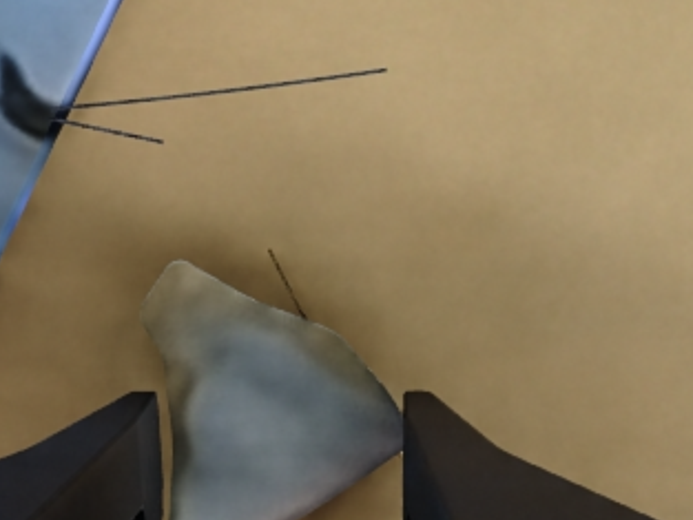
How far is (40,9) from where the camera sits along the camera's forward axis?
0.180 meters

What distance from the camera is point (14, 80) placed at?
18.6 cm

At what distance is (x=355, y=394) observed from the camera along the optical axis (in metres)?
0.194

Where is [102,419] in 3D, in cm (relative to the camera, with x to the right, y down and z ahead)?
(-2.3, 1.5, 17.9)

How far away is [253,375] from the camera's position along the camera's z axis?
192mm

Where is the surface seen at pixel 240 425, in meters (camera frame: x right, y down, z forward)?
(-0.011, 0.017, 0.196)

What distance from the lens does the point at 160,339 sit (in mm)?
190

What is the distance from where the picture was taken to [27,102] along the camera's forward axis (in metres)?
0.188

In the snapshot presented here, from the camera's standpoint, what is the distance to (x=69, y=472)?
15.4 cm

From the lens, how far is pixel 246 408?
0.195 meters

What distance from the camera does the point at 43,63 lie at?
18.4 cm
